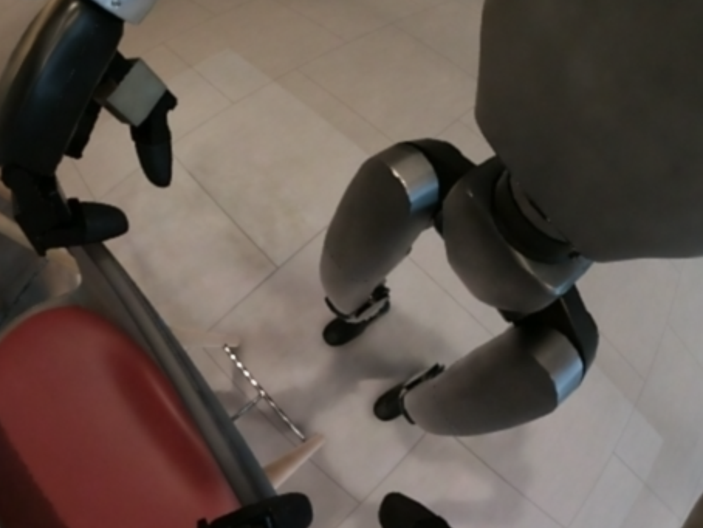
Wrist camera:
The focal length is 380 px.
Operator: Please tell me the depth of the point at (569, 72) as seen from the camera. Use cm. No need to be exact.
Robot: 13
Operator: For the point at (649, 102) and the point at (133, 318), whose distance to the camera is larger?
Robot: point at (133, 318)
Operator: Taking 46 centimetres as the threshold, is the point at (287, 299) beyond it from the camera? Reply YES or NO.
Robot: YES
